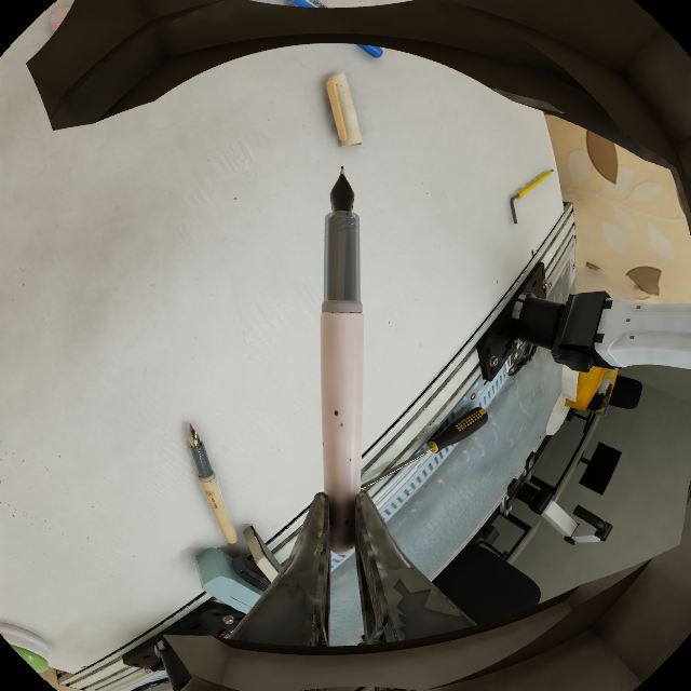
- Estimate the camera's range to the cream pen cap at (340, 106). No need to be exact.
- The estimated depth of the cream pen cap at (340, 106) from the camera is 6 inches.
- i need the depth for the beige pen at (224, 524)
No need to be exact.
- The beige pen at (224, 524) is at a depth of 8 inches.
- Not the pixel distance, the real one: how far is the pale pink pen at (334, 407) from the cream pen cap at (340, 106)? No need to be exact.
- A straight line from the pale pink pen at (334, 407) to the cream pen cap at (340, 106) would be 7 inches long.
